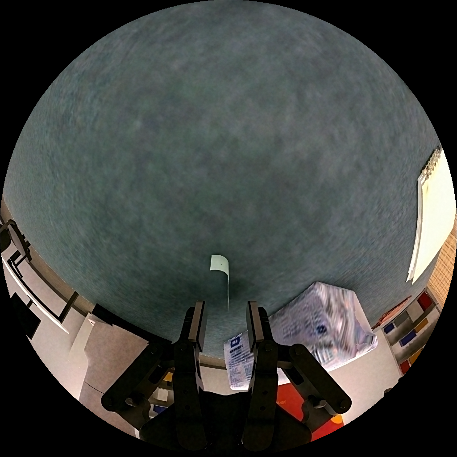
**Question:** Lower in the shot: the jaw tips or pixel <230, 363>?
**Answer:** pixel <230, 363>

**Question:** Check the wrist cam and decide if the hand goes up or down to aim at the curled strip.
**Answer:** up

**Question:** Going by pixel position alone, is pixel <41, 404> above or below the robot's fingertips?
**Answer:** below

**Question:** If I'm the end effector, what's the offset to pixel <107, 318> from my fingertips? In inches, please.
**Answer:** 8.8 inches to the left / 4.9 inches down / 1.6 inches forward

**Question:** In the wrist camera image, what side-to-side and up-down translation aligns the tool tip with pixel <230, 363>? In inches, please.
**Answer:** 0.2 inches to the right / 6.6 inches down

